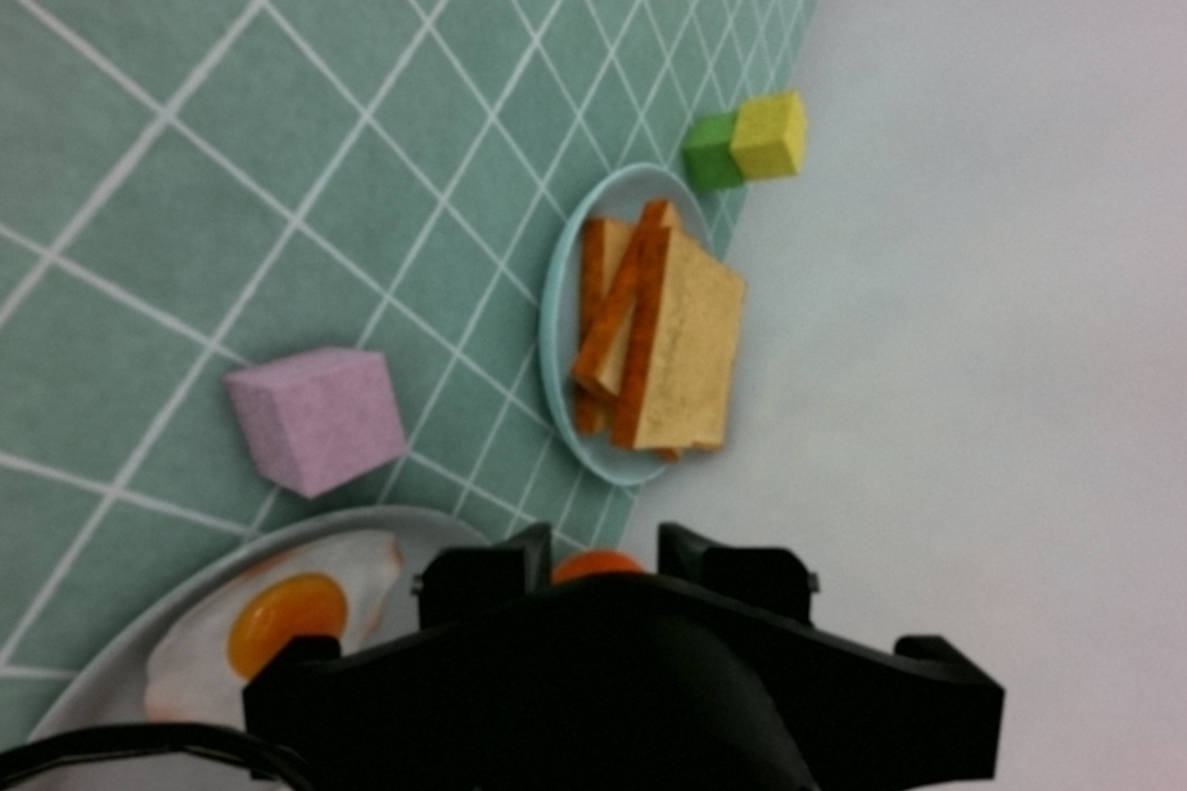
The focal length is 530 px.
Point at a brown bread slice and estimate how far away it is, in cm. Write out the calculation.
Position in the image: (699, 344)
Opposite edges: (665, 447), (699, 246)
Size in the image = sqrt((699 - 665)^2 + (447 - 246)^2) = 204 px
Real size: about 11.0 cm
Depth = focal length * real size / size in the image = 530 * 11.0 / 204 = 28.6 cm
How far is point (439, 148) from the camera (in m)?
0.211
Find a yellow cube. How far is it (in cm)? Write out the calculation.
Position in the image: (781, 145)
Opposite edges: (732, 140), (805, 131)
Size in the image = sqrt((805 - 732)^2 + (140 - 131)^2) = 74 px
Real size: about 4.7 cm
Depth = focal length * real size / size in the image = 530 * 4.7 / 74 = 33.7 cm
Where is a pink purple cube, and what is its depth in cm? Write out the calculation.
Position in the image: (292, 444)
Opposite edges: (246, 441), (395, 401)
Size in the image = sqrt((395 - 246)^2 + (441 - 401)^2) = 154 px
Real size: about 4.7 cm
Depth = focal length * real size / size in the image = 530 * 4.7 / 154 = 16.2 cm
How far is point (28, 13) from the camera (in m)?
0.121
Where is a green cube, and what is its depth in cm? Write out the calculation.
Position in the image: (708, 152)
Opposite edges: (708, 117), (715, 189)
Size in the image = sqrt((715 - 708)^2 + (189 - 117)^2) = 72 px
Real size: about 4.7 cm
Depth = focal length * real size / size in the image = 530 * 4.7 / 72 = 34.6 cm
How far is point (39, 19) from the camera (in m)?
0.123
